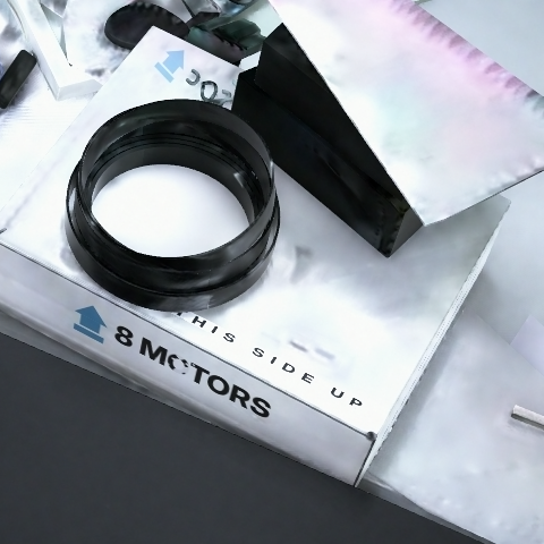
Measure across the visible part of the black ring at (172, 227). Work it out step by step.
True span ~ 21.3 cm
Edge pixels: (172, 98), (172, 312)
Span in pixels = 312 - 98 = 214 px
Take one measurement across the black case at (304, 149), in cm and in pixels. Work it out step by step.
True span ~ 22.8 cm
Edge pixels: (235, 88), (406, 240)
Span in pixels = sqrt((406 - 235)**2 + (240 - 88)**2) = 229 px
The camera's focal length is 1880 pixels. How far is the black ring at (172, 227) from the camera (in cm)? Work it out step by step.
Distance = focal length * true span / span in pixels = 1880 * 21.3 / 214 = 187.1 cm
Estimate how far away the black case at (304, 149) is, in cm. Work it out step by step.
Distance = focal length * true span / span in pixels = 1880 * 22.8 / 229 = 187.2 cm
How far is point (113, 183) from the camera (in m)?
1.85
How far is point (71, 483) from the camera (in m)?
1.74
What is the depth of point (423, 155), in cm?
173.5
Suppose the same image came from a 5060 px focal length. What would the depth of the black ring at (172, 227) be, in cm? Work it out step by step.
Distance = focal length * true span / span in pixels = 5060 * 21.3 / 214 = 503.6 cm
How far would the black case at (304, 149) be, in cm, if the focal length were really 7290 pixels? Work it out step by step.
Distance = focal length * true span / span in pixels = 7290 * 22.8 / 229 = 725.8 cm
